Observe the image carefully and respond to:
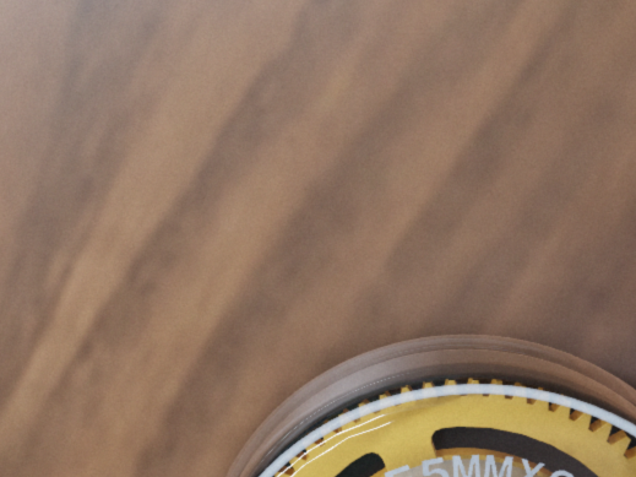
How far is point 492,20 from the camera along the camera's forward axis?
0.301ft

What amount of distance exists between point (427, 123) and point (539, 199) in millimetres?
12

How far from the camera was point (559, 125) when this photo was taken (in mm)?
93

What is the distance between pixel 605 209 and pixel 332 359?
0.03 metres

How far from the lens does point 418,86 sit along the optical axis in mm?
93

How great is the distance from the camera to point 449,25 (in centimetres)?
9.2

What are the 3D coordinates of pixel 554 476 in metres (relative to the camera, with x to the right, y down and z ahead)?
(0.018, 0.018, 0.081)

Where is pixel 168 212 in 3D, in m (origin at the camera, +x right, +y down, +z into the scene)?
(-0.014, -0.002, 0.095)

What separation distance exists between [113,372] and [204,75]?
0.03 meters

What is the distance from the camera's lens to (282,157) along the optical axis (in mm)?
94

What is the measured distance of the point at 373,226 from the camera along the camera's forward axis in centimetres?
9.5

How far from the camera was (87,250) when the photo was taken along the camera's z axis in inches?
3.79

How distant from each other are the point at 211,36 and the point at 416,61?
18mm

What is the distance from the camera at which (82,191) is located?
96 millimetres

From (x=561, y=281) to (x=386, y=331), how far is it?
16mm

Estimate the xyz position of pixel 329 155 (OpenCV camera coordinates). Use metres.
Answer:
(0.001, -0.007, 0.094)

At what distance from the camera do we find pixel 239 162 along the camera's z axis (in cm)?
9.5

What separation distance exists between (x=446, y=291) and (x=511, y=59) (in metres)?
0.02
